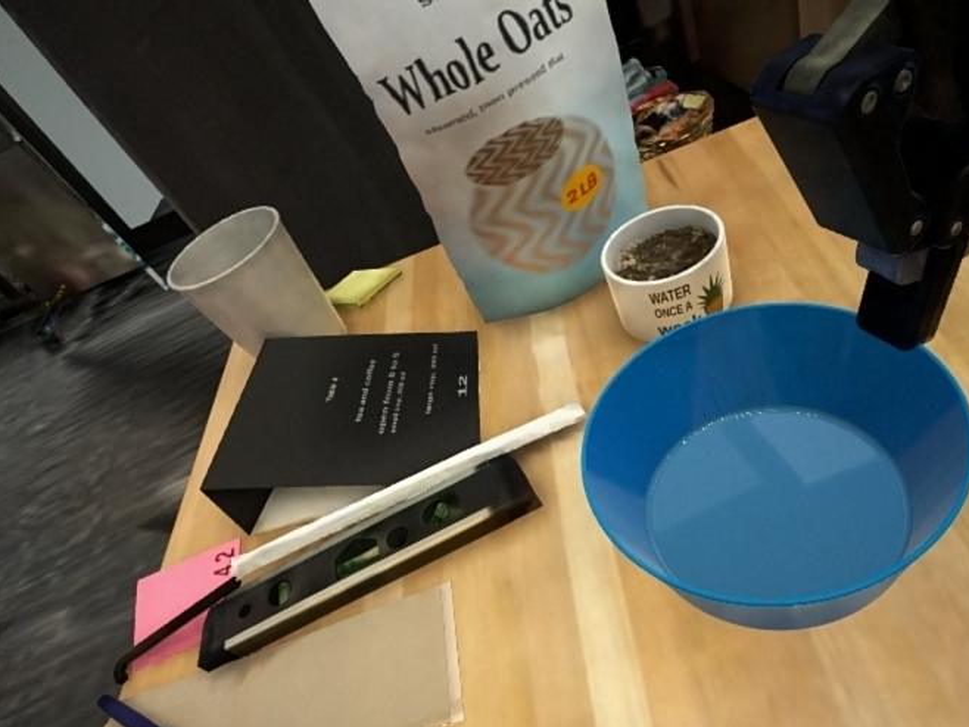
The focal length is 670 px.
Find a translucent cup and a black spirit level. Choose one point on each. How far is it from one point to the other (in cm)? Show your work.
Translucent cup: pixel (243, 292), depth ~ 50.7 cm
Black spirit level: pixel (349, 562), depth ~ 41.0 cm
Gap in the image plane ~ 21.4 cm
Depth gap = 50.7 - 41.0 = 9.7 cm
Distance = sqrt(gap in the image plane**2 + depth gap**2) = sqrt(21.4**2 + 9.7**2) = 23.5 cm
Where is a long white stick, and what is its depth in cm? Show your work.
Position in the image: (295, 543)
Opposite edges: (231, 571), (581, 407)
Size in the image = sqrt((581 - 231)**2 + (571 - 407)**2) = 387 px
Actual size ~ 24.2 cm
Depth = focal length * actual size / size in the image = 670 * 24.2 / 387 = 41.9 cm
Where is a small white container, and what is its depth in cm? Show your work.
Position in the image: (681, 303)
Opposite edges: (611, 291), (727, 248)
Size in the image = sqrt((727 - 611)**2 + (291 - 248)**2) = 124 px
Actual size ~ 7.6 cm
Depth = focal length * actual size / size in the image = 670 * 7.6 / 124 = 41.1 cm
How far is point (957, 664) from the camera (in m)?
0.276
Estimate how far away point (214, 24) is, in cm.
71.1
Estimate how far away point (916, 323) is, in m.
0.208
